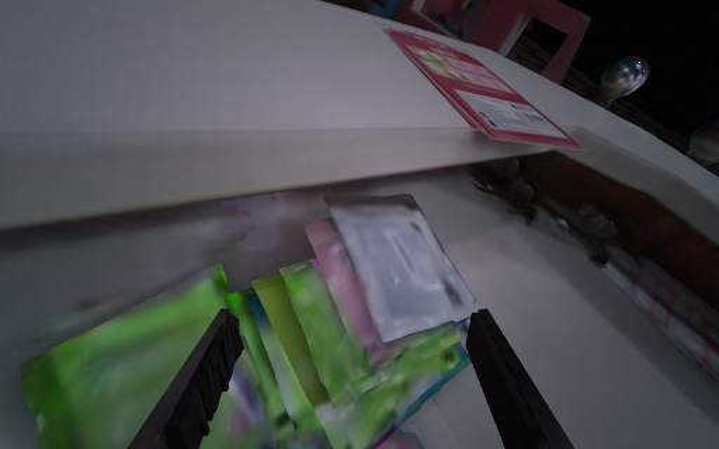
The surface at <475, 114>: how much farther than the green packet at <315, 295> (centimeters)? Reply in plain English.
Depth difference is 4.4 centimetres.

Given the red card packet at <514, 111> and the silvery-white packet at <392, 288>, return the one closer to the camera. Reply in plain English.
Closer: the silvery-white packet

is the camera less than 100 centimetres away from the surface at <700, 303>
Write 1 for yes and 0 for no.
1

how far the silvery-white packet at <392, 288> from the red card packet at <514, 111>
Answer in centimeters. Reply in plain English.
About 20.3 centimetres, straight-line.

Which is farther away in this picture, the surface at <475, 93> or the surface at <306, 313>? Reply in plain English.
The surface at <475, 93> is the more distant one.

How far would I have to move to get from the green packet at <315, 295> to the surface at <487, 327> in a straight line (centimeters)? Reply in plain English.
About 10.1 centimetres, straight-line.

